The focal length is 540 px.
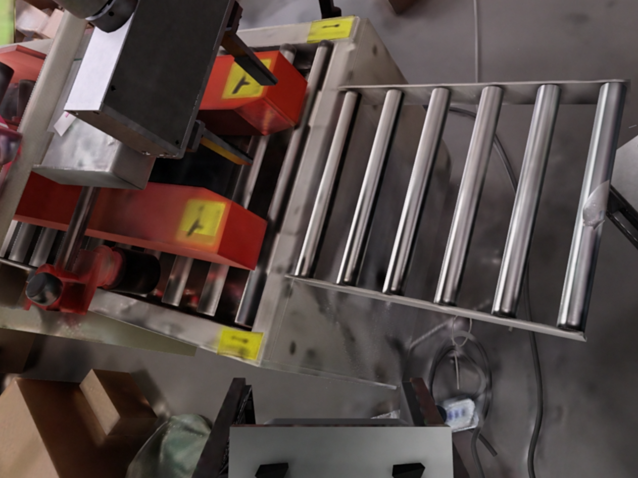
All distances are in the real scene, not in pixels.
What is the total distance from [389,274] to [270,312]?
178 millimetres

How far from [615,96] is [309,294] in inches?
17.66

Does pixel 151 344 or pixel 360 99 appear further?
pixel 151 344

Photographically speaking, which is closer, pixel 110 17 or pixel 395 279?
pixel 110 17

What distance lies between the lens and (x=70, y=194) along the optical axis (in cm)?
86.9

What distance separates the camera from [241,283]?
2.784ft

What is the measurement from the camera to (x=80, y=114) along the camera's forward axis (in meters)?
0.392

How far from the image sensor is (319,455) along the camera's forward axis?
0.065 metres

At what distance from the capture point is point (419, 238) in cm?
110.1

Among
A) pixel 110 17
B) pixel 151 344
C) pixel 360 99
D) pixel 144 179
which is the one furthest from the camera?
pixel 151 344

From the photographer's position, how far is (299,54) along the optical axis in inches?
34.71

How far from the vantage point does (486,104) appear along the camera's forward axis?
25.82 inches

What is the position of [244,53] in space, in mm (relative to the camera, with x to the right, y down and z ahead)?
(-69, -173, 501)

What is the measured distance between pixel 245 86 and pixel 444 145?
0.555m

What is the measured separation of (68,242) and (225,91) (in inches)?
11.49

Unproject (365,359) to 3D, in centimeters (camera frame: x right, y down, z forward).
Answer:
(8.4, 21.6, 95.9)

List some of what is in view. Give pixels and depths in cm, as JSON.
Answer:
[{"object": "silver roller conveyor", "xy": [603, 94], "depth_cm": 59.1}]

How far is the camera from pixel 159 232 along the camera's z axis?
740mm
